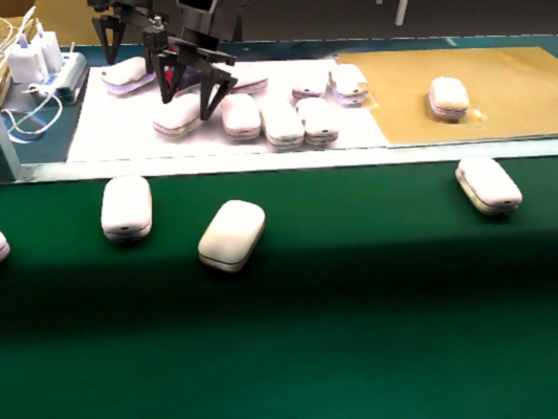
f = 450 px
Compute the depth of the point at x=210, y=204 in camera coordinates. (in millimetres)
601 millimetres

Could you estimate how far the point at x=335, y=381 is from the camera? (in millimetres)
428 millimetres

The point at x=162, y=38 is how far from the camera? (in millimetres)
595 millimetres

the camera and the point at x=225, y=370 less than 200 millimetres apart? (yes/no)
No

